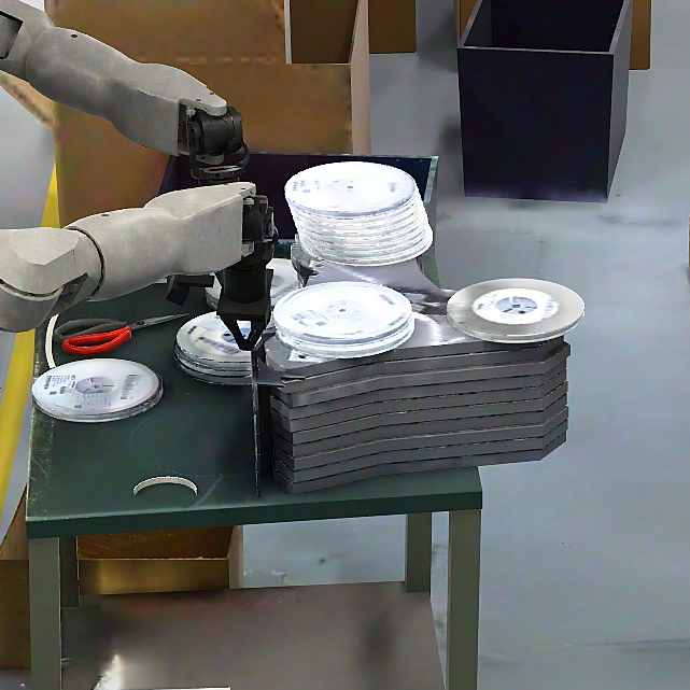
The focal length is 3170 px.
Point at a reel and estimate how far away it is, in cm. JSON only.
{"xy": [501, 317], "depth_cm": 406.5}
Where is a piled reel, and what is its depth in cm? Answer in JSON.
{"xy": [379, 348], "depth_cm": 400.2}
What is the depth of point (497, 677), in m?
5.010
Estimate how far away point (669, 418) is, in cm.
582.8
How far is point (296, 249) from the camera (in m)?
4.302
